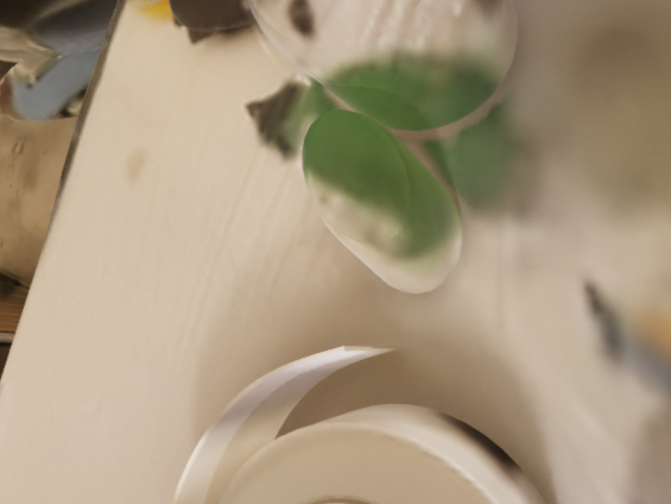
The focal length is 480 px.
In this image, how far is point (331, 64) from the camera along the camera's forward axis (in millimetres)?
108

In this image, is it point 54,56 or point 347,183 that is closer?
point 347,183

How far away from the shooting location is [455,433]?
0.355 ft

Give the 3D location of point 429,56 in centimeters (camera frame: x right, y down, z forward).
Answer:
(2.1, -4.4, 10.6)

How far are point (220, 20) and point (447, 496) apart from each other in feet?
0.53

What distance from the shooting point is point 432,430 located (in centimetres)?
10.3

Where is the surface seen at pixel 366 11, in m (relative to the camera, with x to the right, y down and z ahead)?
(0.007, -0.051, 0.101)

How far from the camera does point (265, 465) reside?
10.4 centimetres

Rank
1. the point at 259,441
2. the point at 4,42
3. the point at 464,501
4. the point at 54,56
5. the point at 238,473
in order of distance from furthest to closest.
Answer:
the point at 54,56 → the point at 4,42 → the point at 259,441 → the point at 238,473 → the point at 464,501

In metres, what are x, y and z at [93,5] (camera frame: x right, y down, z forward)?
(-0.155, -0.158, 0.309)

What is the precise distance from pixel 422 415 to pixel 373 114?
8.1cm

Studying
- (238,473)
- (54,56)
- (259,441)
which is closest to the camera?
(238,473)

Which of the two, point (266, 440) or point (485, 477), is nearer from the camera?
point (485, 477)

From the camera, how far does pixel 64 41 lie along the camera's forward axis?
354 millimetres

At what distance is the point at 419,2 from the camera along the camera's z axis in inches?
3.88

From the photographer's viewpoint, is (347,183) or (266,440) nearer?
(347,183)

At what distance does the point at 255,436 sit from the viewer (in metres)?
0.13

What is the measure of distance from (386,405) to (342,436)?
0.099 ft

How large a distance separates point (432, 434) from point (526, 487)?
0.03m

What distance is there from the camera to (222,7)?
0.17 metres

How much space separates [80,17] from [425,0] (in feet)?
1.00

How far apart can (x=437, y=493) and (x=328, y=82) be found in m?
0.09

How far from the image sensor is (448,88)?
119 millimetres
